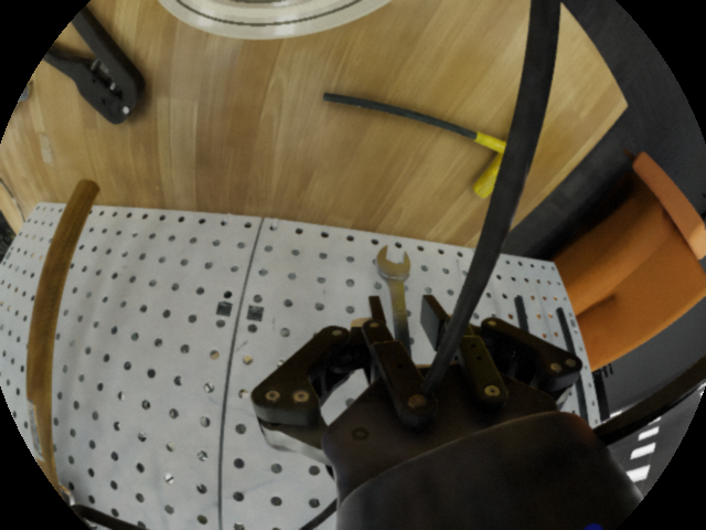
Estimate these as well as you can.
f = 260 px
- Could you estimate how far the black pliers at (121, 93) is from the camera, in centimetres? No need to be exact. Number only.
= 11
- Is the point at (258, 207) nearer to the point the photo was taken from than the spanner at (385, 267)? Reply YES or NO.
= NO.
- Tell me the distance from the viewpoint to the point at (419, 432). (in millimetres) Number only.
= 62
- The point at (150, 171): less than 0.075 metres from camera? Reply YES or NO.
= NO.
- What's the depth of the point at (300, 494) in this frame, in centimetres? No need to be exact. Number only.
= 12
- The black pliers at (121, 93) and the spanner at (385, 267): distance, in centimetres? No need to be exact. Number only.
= 26
